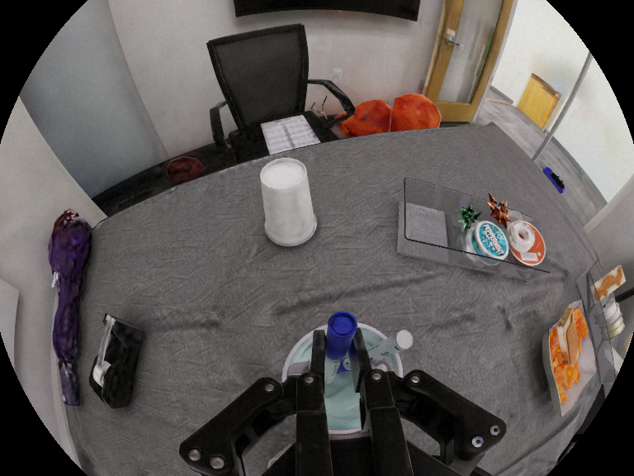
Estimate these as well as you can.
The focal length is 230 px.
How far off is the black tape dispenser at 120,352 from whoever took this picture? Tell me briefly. The black tape dispenser at 120,352 sits about 232 millimetres away.
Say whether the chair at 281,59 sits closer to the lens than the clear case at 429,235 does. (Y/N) N.
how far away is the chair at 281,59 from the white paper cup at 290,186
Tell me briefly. About 949 millimetres apart.
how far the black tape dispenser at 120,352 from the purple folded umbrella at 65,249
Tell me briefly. My estimate is 273 millimetres.
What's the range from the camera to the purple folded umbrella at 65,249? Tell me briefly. The camera is 268 millimetres from the purple folded umbrella at 65,249.
